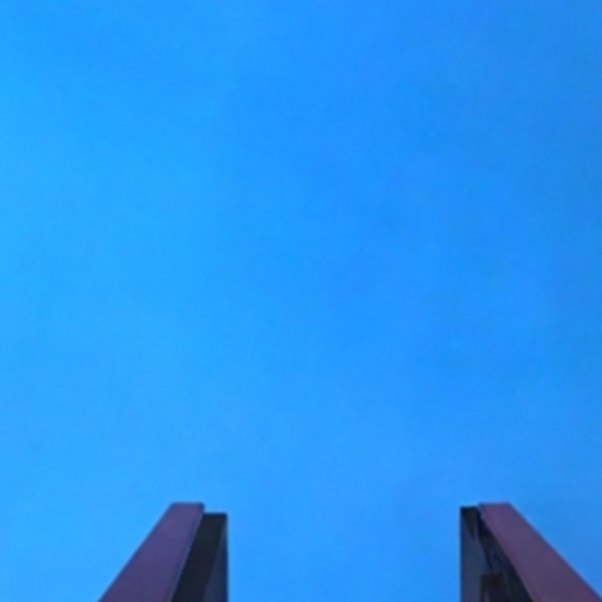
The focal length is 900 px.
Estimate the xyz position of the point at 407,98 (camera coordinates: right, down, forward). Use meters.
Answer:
(0.032, -0.060, 0.266)

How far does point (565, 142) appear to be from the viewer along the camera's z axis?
10.28 inches

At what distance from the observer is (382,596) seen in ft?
0.73

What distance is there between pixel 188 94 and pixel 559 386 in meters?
0.14

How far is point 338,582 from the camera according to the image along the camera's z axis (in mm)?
223

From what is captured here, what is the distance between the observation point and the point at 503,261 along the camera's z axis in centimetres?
24.9

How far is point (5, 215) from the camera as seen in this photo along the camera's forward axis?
255 millimetres

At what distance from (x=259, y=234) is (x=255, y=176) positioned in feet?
0.06

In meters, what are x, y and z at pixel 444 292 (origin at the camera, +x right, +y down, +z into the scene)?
(0.039, -0.002, 0.247)

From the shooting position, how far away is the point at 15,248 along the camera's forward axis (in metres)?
0.25

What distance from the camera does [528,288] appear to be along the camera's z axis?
24.7 cm

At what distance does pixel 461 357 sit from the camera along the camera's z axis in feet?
0.79

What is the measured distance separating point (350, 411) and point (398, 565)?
0.04m

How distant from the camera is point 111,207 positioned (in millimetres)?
255

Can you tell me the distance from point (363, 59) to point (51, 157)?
0.10m

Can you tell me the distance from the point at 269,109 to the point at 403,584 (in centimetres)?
13.7

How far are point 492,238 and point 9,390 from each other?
0.449 ft

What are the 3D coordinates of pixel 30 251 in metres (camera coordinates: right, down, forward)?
(-0.075, -0.014, 0.251)
